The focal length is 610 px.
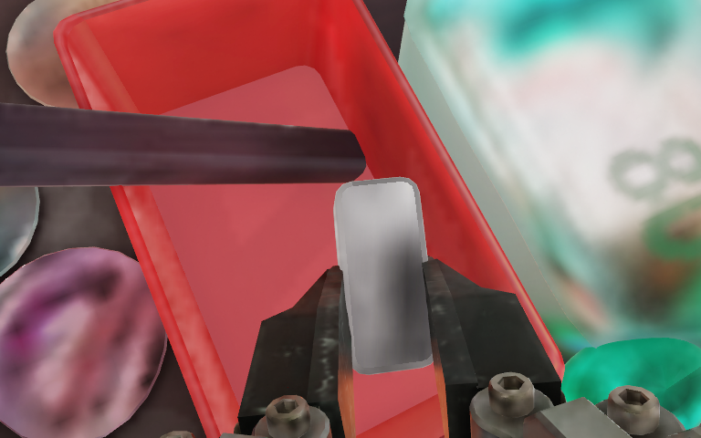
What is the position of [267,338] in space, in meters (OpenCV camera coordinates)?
(-0.013, 0.019, 0.099)

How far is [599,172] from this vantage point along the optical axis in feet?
0.553

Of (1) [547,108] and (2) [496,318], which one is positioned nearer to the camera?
(2) [496,318]

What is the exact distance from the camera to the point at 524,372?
8.2 cm

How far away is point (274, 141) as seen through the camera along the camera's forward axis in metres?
0.183

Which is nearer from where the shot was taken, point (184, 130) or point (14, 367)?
point (184, 130)

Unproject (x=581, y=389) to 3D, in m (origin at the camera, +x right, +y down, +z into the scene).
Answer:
(0.060, 0.044, 0.156)

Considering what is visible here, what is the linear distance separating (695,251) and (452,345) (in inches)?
4.26

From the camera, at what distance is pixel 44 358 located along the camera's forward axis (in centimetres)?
18.9

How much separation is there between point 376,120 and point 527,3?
5.8cm

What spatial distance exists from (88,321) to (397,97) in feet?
0.395

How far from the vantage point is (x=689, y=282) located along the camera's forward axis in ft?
0.530

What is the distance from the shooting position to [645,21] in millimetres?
187

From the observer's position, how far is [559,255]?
6.53 inches

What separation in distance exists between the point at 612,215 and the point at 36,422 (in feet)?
0.583

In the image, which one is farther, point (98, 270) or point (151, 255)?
point (98, 270)

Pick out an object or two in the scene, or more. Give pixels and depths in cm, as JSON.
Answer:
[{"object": "long dark bar", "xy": [261, 159], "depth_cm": 17.7}]

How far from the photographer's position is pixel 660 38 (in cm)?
18.5
